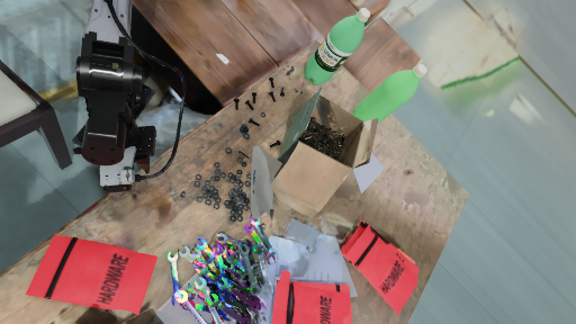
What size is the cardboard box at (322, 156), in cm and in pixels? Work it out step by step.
Actual span ≈ 30.2 cm
Opposite edges: (294, 209), (347, 111)
Span in the image = sqrt((347 - 294)^2 + (209 - 111)^2) = 111 px
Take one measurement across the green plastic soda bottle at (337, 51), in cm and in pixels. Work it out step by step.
Actual span ≈ 8.5 cm
Opposite edges: (324, 39), (346, 59)
Span in the image = sqrt((346 - 324)^2 + (59 - 39)^2) = 30 px
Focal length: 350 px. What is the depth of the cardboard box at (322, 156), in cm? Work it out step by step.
Depth = focal length * actual span / span in the image = 350 * 30.2 / 111 = 95.2 cm
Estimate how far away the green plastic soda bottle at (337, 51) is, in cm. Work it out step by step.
Depth = focal length * actual span / span in the image = 350 * 8.5 / 30 = 99.2 cm
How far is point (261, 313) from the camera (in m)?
0.774
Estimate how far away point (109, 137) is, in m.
0.494
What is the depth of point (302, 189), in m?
0.900
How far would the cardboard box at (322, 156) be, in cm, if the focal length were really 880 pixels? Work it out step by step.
Depth = focal length * actual span / span in the image = 880 * 30.2 / 111 = 239.4 cm
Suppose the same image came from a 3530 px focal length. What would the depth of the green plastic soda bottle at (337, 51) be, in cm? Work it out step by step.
Depth = focal length * actual span / span in the image = 3530 * 8.5 / 30 = 1000.2 cm
